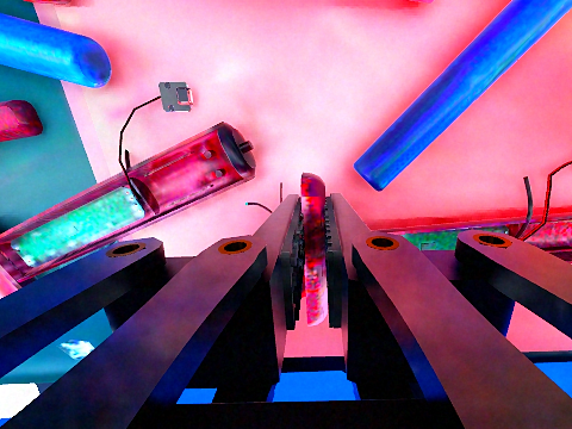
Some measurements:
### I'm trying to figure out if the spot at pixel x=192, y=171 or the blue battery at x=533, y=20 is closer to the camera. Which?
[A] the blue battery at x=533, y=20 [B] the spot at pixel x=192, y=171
[A] the blue battery at x=533, y=20

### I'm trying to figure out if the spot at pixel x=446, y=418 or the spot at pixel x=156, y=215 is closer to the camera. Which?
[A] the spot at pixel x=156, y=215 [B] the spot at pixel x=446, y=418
[B] the spot at pixel x=446, y=418

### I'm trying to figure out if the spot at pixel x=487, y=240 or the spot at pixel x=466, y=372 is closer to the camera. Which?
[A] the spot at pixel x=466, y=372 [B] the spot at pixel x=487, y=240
[A] the spot at pixel x=466, y=372

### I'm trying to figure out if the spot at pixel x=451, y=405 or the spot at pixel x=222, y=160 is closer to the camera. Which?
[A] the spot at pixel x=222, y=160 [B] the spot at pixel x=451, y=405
[B] the spot at pixel x=451, y=405

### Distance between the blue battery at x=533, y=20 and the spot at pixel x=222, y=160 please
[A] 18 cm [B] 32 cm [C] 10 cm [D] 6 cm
[A] 18 cm

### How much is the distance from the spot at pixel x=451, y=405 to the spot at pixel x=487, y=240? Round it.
4 cm

